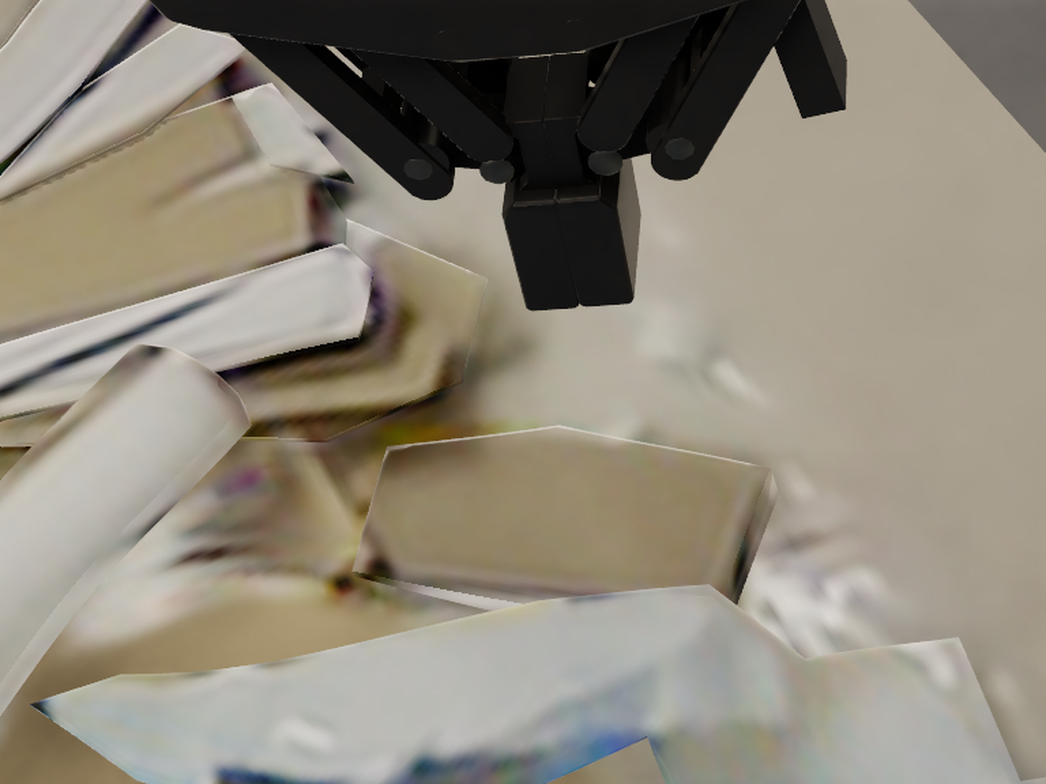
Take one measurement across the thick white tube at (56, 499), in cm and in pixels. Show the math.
Real span ≈ 2.3 cm
Opposite edges: (16, 464), (123, 557)
Span in the image = √((123 - 16)² + (557 - 464)²) = 142 px
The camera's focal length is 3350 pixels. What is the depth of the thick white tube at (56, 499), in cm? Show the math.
Distance from the camera = focal length × real span / span in the image = 3350 × 2.3 / 142 = 54.3 cm
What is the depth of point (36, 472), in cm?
53.5
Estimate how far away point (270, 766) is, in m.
0.50
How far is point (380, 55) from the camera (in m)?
0.42
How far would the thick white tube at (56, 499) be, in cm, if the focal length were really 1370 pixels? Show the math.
Distance from the camera = focal length × real span / span in the image = 1370 × 2.3 / 142 = 22.2 cm
